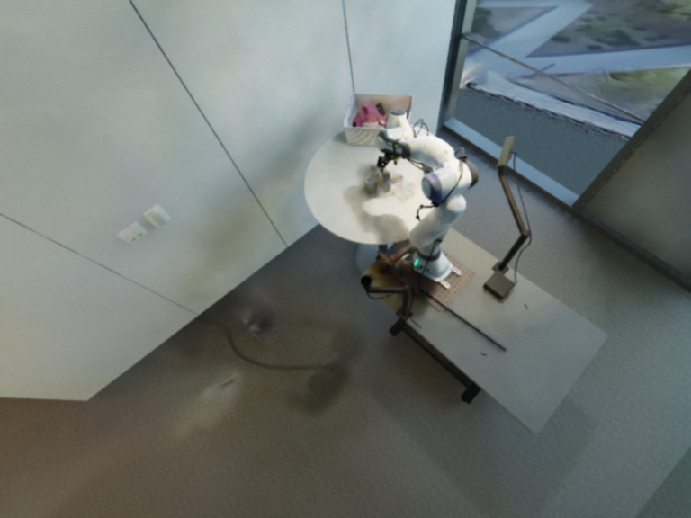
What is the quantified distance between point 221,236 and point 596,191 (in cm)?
294.0

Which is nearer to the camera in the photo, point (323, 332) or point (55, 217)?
point (55, 217)

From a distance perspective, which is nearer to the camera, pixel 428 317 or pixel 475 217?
pixel 428 317

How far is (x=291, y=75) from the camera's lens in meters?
1.874

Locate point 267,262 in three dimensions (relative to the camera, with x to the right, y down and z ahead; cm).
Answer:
(-72.9, 3.0, 300.9)

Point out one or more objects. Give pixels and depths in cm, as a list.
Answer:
- pink cloth (372, 113): 194.4 cm
- crumpled towel (389, 179): 184.9 cm

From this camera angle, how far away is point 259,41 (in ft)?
5.345

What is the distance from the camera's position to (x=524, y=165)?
3020 mm

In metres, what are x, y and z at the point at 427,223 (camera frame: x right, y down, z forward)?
(0.363, -0.157, 1.416)

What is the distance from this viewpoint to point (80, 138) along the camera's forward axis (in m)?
1.419

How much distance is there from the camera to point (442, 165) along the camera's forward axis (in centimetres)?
121.8

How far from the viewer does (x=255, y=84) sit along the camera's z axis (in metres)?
1.767

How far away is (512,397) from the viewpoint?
1.499 metres

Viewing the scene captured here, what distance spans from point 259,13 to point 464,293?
5.723 ft

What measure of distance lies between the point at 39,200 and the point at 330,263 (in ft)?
6.418

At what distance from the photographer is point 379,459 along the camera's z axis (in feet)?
7.315

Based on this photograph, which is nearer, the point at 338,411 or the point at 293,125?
the point at 293,125

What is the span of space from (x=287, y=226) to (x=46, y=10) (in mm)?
1887
